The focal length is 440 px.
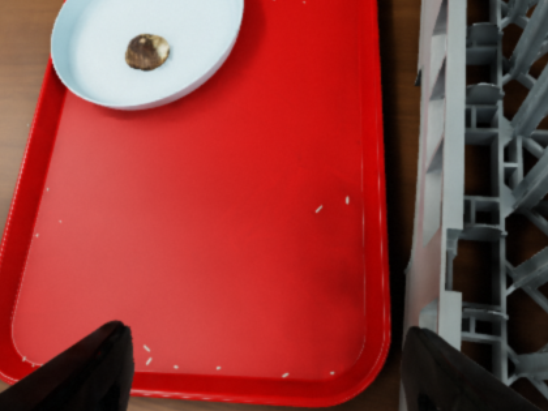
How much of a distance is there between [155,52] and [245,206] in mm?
171

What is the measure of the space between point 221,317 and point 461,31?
23.4cm

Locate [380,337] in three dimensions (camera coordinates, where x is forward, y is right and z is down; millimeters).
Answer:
(279, 67, 83)

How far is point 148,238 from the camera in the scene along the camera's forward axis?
0.35 m

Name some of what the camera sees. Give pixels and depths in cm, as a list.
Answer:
- gray dishwasher rack [450,103]: 23.8 cm

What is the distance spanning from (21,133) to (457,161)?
385 mm

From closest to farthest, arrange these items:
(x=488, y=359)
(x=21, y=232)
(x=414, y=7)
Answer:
1. (x=488, y=359)
2. (x=21, y=232)
3. (x=414, y=7)

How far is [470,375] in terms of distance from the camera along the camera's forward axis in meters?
0.07

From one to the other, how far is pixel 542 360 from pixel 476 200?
109 mm

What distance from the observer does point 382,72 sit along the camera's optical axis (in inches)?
14.71

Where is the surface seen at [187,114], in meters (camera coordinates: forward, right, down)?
(0.386, -0.075, -0.079)

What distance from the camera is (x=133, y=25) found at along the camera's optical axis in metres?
0.43

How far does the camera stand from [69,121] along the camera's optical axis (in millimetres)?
405

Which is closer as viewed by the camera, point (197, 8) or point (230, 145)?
point (230, 145)

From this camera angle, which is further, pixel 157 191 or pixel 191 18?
pixel 191 18

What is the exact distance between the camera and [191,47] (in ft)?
1.34

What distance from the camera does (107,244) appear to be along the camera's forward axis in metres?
0.35

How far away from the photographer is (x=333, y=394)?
10.62 inches
